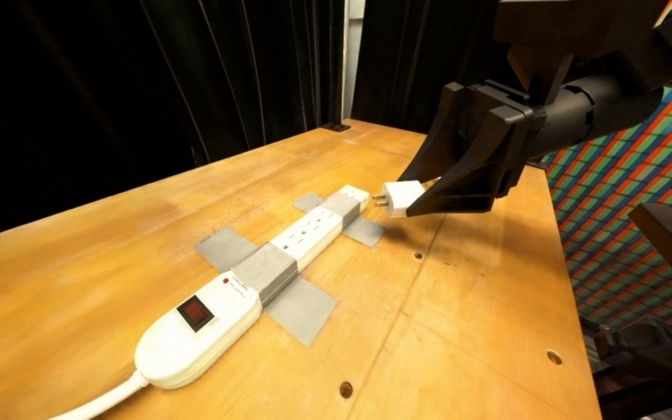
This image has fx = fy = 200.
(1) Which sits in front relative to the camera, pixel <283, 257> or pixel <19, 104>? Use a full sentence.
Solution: Of pixel <283, 257> and pixel <19, 104>, the one in front from the camera's view is pixel <283, 257>.
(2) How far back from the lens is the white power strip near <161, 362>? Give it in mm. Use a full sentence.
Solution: The depth of the white power strip near <161, 362> is 136 millimeters.
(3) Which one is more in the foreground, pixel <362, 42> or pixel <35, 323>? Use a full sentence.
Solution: Comparing pixel <362, 42> and pixel <35, 323>, the smaller distance from the camera belongs to pixel <35, 323>.
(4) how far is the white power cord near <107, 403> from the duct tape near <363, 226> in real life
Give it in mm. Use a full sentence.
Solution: The distance from the duct tape near <363, 226> to the white power cord near <107, 403> is 264 millimeters.
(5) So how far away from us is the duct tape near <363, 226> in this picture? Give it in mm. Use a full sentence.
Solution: The depth at the duct tape near <363, 226> is 293 millimeters.
